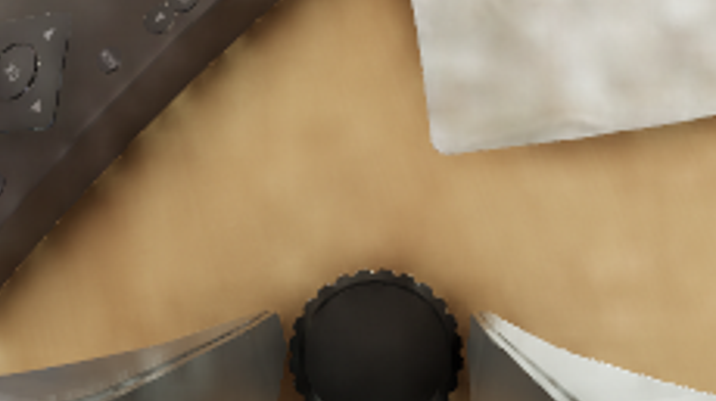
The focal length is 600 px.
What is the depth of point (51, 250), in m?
0.117
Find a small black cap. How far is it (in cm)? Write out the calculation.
Location: (365, 362)
Opposite edges: (293, 354), (460, 354)
Apparent size = 460 - 293 = 167 px
True size ≈ 3.1 cm
Distance = focal length · true size / apparent size = 600 · 3.1 / 167 = 11.1 cm
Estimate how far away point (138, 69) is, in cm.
10.9
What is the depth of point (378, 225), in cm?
11.9
